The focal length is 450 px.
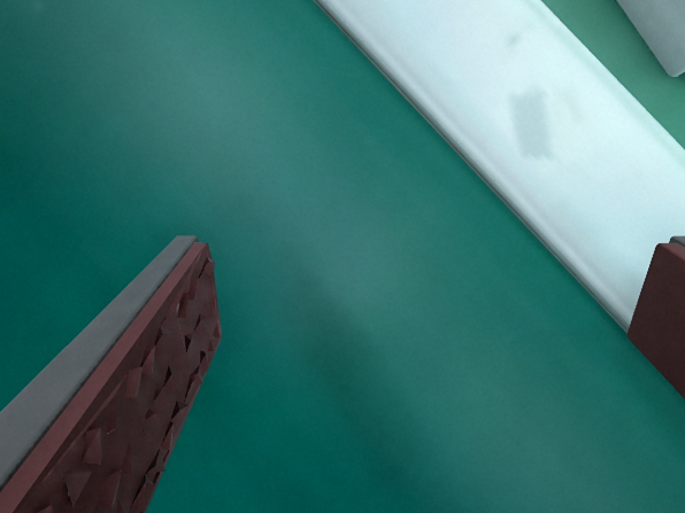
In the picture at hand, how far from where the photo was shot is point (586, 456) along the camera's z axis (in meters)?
0.118

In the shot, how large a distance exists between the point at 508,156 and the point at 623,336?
56mm

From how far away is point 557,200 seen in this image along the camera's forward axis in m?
0.114

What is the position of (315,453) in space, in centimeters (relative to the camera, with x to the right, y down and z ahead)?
(-0.7, 5.5, 12.5)

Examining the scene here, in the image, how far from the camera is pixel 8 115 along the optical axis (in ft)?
0.436

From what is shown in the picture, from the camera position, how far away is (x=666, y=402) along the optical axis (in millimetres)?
115

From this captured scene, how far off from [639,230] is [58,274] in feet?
0.522

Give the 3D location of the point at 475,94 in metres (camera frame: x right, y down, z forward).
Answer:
(0.034, -0.042, 0.116)

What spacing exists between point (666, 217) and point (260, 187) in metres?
0.106

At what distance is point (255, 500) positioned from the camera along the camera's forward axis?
12.6 cm

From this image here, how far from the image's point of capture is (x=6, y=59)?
0.435 ft

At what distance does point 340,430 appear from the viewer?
0.407 feet

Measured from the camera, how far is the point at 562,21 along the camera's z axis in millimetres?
121

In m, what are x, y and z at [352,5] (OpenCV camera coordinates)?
(0.003, -0.066, 0.119)

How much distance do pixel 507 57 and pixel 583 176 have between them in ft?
0.118

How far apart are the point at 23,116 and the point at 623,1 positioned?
0.553 feet

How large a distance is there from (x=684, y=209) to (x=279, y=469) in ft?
0.416

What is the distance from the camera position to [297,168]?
0.125 metres
